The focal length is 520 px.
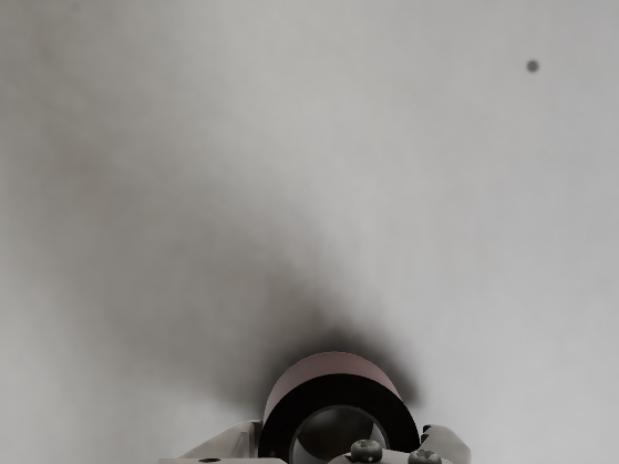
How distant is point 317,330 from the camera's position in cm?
17.3

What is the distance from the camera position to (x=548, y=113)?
0.550ft

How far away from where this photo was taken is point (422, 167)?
17.0 cm

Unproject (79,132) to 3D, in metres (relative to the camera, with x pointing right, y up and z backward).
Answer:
(-0.076, 0.033, -0.173)

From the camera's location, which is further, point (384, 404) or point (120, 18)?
point (120, 18)

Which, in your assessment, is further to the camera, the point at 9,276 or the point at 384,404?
the point at 9,276

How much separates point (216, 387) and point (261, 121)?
90 mm

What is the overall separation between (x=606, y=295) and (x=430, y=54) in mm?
99

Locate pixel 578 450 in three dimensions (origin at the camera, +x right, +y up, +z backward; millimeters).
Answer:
(90, -73, -171)

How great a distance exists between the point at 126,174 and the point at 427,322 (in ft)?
0.366

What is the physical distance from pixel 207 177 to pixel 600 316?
0.454 feet

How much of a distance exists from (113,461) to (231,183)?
0.102 metres

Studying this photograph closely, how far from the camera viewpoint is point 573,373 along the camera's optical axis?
0.170 metres

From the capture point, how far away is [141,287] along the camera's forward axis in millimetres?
174

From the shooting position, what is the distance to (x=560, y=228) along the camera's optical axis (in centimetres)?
16.9

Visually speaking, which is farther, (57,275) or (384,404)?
(57,275)

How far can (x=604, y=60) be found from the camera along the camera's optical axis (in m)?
0.166

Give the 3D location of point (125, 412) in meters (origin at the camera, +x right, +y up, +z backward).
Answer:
(-0.062, -0.060, -0.176)

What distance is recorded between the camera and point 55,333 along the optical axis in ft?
0.578

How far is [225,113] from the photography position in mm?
171

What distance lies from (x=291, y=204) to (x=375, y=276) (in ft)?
0.121
